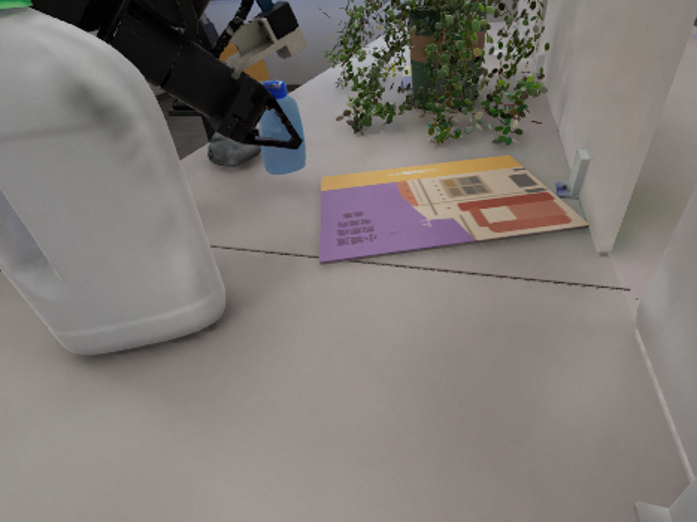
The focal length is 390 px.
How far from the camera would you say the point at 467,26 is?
0.52 metres

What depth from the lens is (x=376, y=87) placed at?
66.5 cm

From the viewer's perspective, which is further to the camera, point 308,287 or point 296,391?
point 308,287

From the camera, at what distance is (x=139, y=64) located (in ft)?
1.18

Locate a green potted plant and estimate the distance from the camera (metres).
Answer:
(445, 63), 0.544 metres

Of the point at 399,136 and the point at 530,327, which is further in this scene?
the point at 399,136

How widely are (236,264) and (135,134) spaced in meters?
0.18

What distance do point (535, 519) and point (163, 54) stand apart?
44.0 cm

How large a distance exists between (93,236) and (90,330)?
0.08 meters

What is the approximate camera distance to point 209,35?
0.86 meters

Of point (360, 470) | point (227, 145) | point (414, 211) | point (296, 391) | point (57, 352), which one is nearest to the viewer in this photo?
point (360, 470)

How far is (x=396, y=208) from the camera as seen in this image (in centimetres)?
43.4

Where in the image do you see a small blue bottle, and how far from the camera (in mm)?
(287, 164), 482 mm

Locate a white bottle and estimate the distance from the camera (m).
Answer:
(88, 155), 0.215 m

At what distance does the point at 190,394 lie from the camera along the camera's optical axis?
0.863 ft

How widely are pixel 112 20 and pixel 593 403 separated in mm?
476

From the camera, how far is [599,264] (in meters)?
0.33

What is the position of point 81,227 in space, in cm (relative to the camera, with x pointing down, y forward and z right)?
(-2.0, 23.6, -15.9)

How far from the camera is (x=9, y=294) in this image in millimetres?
374

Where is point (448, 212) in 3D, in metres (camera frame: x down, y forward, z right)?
(-0.052, 0.416, 0.108)
